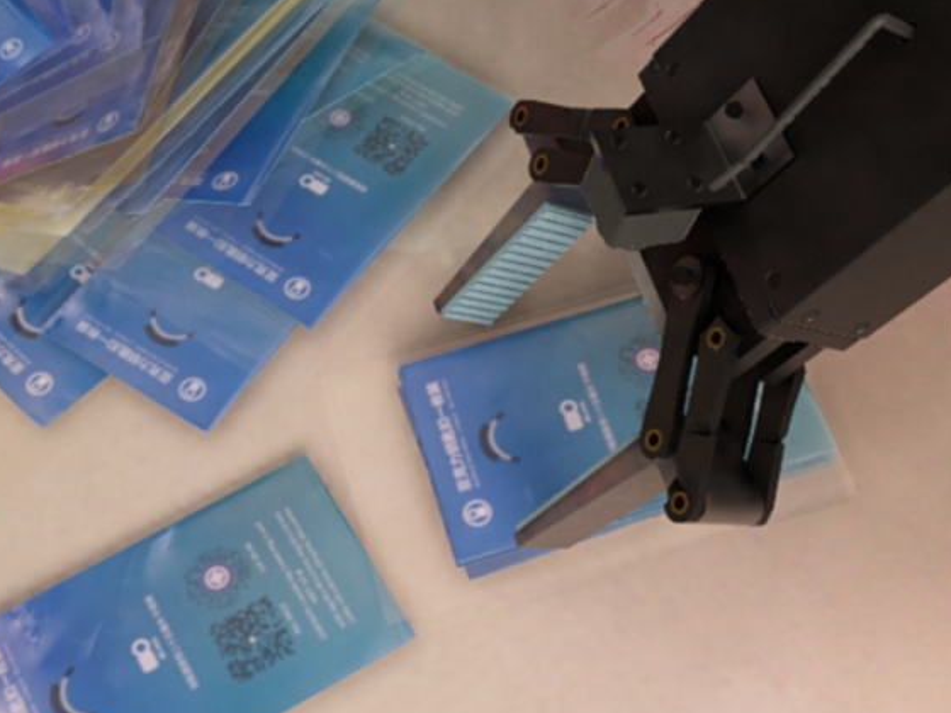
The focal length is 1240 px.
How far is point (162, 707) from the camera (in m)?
0.408
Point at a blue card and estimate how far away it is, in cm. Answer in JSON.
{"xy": [97, 338], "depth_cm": 46.6}
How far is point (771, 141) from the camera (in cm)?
31.6
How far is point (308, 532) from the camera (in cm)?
43.3
